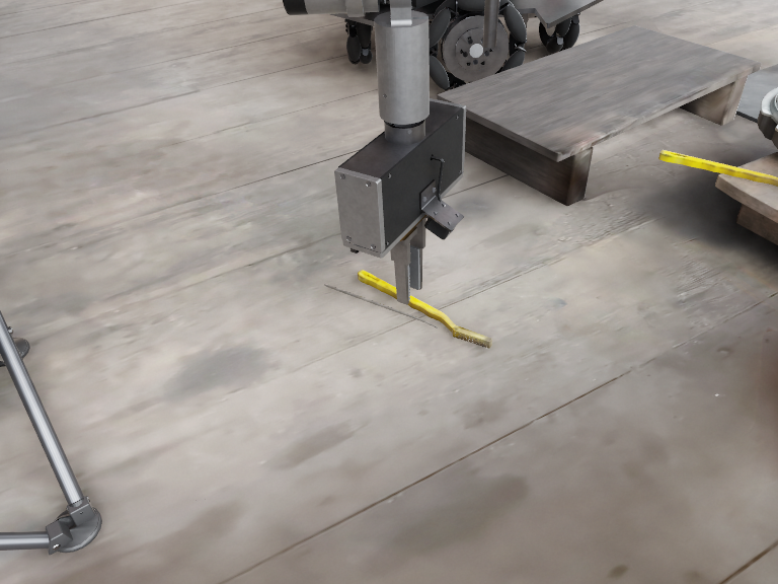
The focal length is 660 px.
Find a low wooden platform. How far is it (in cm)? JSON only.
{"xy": [570, 110], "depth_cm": 90.5}
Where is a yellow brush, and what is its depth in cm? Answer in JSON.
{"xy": [707, 166], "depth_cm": 77.1}
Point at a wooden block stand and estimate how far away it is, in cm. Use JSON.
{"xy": [763, 199], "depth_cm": 72.7}
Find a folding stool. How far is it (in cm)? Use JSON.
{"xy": [81, 519], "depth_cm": 53.6}
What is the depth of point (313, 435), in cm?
60.5
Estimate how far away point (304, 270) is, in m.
0.796
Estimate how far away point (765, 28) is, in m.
1.368
